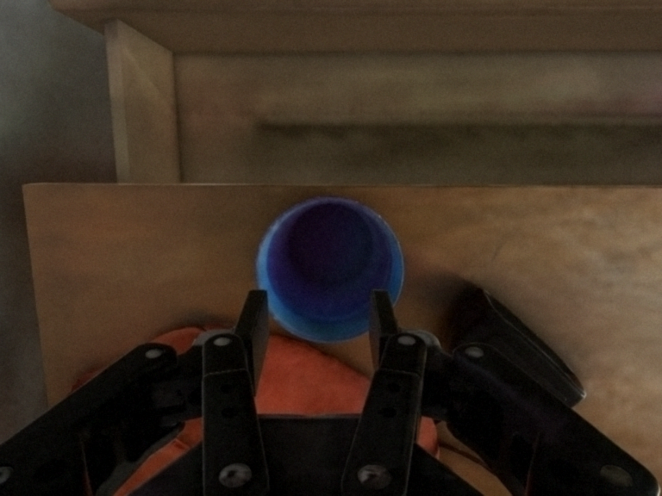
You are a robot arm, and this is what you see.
When the surface at (438,291) and the surface at (21,227) are compared by distance to the camera, the closer is the surface at (438,291).
Comparing the blue cup at (329,294) with the surface at (314,82), the object at greater depth is the surface at (314,82).
The distance from the blue cup at (329,294) to the surface at (438,291) is 89 millimeters.
From the viewpoint of this photo, the surface at (369,58) is 535 millimeters away.
